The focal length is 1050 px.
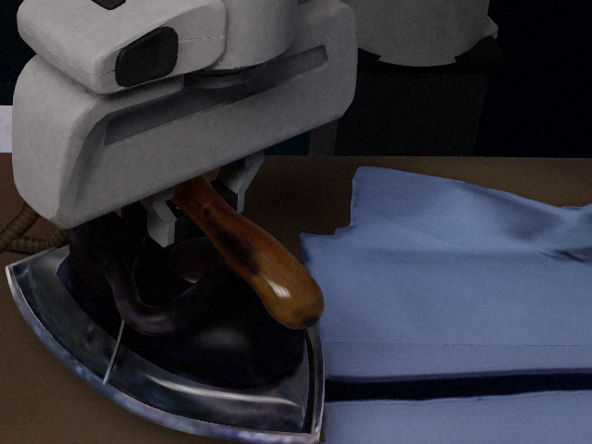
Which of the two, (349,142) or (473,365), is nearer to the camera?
(473,365)

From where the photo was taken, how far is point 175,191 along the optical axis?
56.6cm

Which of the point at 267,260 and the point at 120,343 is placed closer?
the point at 267,260

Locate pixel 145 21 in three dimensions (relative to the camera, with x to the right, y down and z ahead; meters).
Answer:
(-0.064, -0.085, 0.448)

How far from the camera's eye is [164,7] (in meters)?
0.453

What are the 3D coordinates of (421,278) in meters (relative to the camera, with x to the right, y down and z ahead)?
(0.088, 0.040, 0.741)

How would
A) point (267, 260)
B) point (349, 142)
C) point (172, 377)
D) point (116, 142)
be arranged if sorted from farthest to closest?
point (349, 142), point (172, 377), point (267, 260), point (116, 142)

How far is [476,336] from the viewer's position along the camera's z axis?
0.699m

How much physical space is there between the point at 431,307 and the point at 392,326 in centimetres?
3.6

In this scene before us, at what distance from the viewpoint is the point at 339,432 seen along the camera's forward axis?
24.48 inches

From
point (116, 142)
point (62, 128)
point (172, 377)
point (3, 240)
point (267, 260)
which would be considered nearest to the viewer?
point (62, 128)

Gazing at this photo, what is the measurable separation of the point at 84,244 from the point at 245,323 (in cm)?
10.1

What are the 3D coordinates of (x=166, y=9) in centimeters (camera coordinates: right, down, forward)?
(-5.6, -9.1, 45.2)

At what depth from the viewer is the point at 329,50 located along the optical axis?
1.843 feet

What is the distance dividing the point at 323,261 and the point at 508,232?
0.482 ft

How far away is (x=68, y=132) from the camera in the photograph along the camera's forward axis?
458 mm

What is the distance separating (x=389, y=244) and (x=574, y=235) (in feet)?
0.477

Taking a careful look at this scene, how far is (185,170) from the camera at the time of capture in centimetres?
52.9

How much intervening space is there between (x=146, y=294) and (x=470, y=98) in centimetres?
52.0

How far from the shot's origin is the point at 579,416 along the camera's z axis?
64.7 centimetres

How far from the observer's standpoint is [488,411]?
64.5cm

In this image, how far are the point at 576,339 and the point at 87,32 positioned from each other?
1.345 feet

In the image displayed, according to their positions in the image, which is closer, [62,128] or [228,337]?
[62,128]
